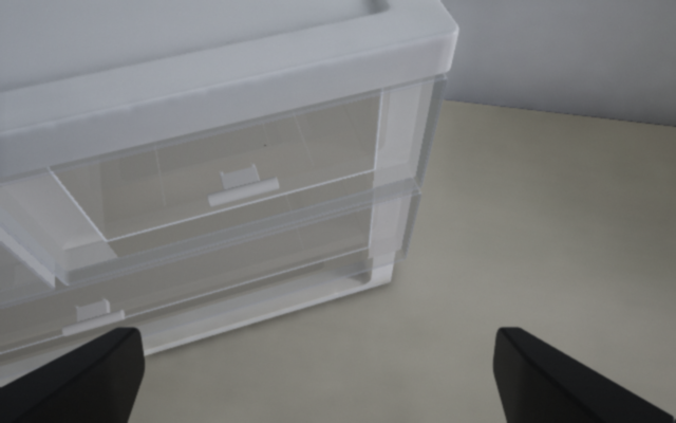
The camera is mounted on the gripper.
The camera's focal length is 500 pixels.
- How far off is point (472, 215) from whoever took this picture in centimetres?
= 41.2
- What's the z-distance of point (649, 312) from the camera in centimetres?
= 36.4
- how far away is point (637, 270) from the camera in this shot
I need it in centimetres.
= 38.3
